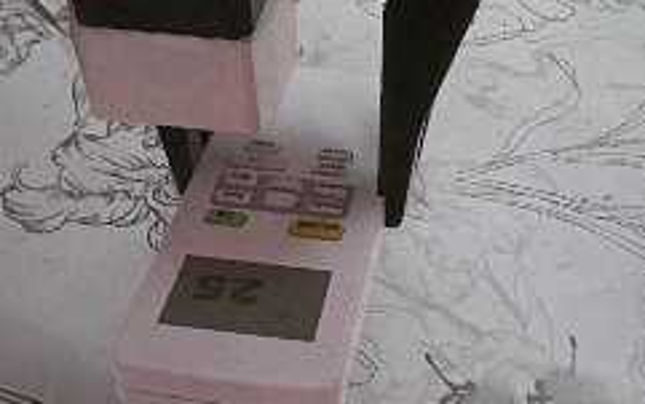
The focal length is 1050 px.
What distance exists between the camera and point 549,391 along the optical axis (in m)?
0.301

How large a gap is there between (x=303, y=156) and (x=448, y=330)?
0.247 feet

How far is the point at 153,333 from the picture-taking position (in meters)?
0.238

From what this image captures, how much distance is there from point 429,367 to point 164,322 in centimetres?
9.8

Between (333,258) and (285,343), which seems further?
(333,258)

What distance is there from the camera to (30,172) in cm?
37.7

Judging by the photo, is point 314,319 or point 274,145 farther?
point 274,145

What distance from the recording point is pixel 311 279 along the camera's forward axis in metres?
0.249

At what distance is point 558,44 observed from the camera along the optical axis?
17.19 inches

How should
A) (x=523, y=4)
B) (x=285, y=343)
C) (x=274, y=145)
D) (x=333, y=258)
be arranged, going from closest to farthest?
(x=285, y=343), (x=333, y=258), (x=274, y=145), (x=523, y=4)

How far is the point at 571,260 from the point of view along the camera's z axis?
341 mm

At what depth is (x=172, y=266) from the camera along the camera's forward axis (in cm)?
25.4

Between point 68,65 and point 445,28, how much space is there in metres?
0.229

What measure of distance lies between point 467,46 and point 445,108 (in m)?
0.044

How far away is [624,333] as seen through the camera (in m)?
0.317

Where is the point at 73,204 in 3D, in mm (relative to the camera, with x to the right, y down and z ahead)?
(-83, 1, 364)

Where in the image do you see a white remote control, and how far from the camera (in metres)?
[250, 303], 0.244 metres

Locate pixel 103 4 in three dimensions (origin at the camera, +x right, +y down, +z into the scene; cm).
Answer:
(-3.4, -3.1, 16.8)
